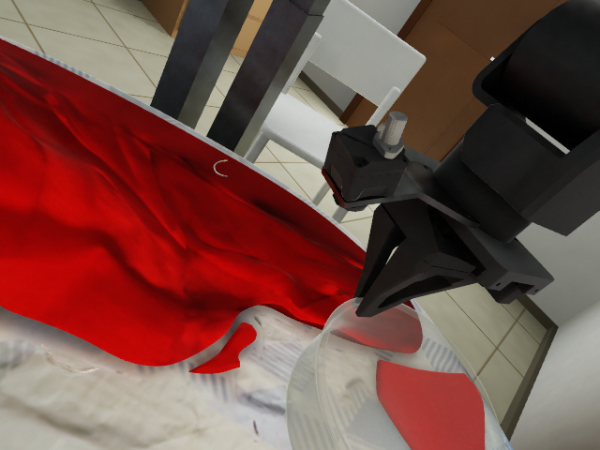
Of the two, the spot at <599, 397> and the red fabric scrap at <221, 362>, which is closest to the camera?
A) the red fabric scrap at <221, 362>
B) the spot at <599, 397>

A

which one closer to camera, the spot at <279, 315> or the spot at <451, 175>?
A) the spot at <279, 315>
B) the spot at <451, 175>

B

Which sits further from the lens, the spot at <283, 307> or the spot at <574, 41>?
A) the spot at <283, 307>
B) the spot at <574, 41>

A

